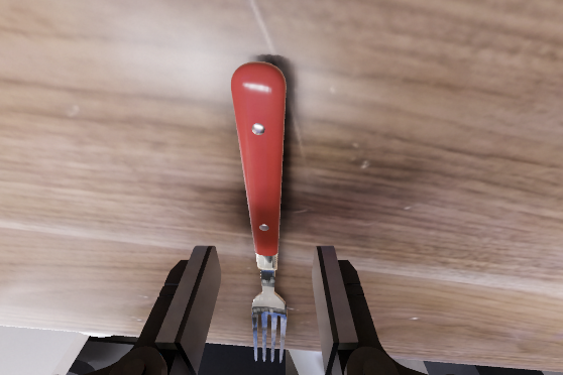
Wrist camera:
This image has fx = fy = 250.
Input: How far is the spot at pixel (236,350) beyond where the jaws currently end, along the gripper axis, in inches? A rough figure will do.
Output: 5 in forward.
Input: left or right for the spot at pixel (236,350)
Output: The answer is left.
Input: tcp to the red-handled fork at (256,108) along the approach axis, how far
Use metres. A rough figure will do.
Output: 0.02 m ahead.
